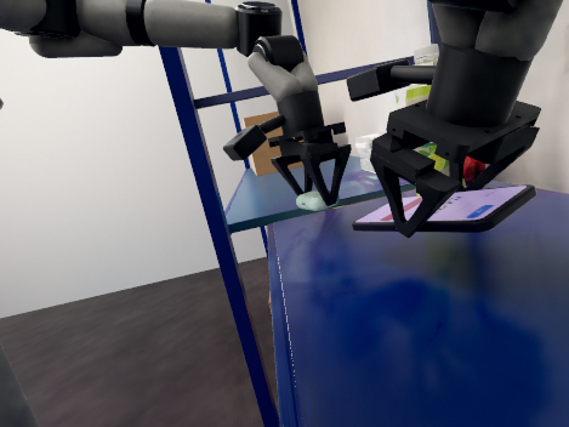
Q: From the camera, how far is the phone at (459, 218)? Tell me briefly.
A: The phone at (459, 218) is at a depth of 9.8 inches.
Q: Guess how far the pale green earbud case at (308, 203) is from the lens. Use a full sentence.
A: The pale green earbud case at (308, 203) is at a depth of 17.7 inches.
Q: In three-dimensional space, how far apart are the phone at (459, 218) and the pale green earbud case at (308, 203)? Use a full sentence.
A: The actual distance between the phone at (459, 218) and the pale green earbud case at (308, 203) is close to 8.8 inches.
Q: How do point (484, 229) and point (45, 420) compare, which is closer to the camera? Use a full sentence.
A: Between point (484, 229) and point (45, 420), the one more in the foreground is point (484, 229).
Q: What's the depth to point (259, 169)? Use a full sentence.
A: The distance between the camera and point (259, 169) comes out to 59.8 inches.
